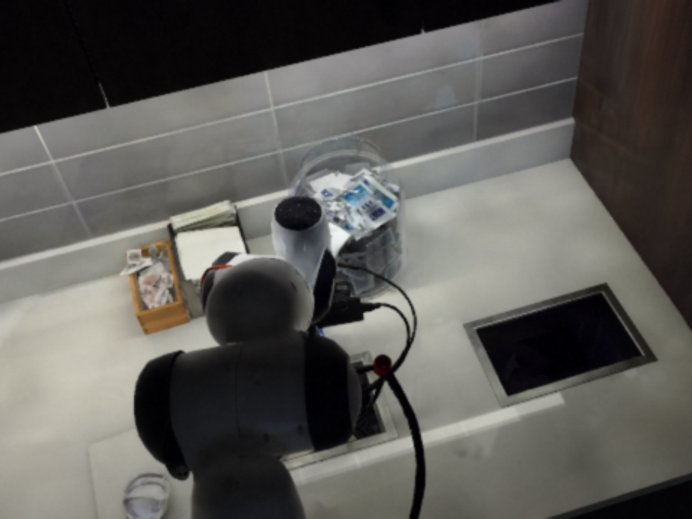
### please estimate depth for the wooden box located at (x=150, y=320)
(Unit: cm)
~150 cm

### I want the one farther from the camera, the point at (x=162, y=317) or the round white container located at (x=150, y=488).
the point at (x=162, y=317)

### camera to the napkins located at (x=196, y=219) distance pls
(Unit: cm)
~155 cm

